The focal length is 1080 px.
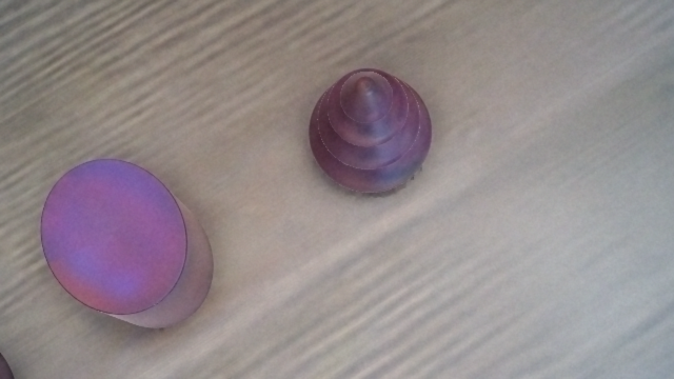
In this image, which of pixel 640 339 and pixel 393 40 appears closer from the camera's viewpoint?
pixel 640 339

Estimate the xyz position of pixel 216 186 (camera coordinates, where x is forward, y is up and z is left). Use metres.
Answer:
(0.313, 0.001, 0.035)

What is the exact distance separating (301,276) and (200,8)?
0.087m

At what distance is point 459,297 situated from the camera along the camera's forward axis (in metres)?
0.303

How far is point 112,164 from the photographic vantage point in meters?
0.275

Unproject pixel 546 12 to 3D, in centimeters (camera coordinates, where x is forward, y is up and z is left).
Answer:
(31.9, 5.2, -6.2)

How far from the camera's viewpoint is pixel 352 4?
1.058 feet

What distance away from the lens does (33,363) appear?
30.5cm

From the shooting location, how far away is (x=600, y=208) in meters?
0.306

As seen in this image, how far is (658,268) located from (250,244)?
0.376ft

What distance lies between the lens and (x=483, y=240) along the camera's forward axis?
0.306 m

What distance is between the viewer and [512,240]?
0.305 meters

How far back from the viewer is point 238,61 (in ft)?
1.053

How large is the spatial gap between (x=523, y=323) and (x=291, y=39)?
0.107 m

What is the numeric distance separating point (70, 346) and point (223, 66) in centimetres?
9.2

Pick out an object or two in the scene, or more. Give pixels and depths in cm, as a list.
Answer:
- tall red cylinder [90, 250]: 27.1 cm
- dark red ridged cone [357, 150]: 28.7 cm
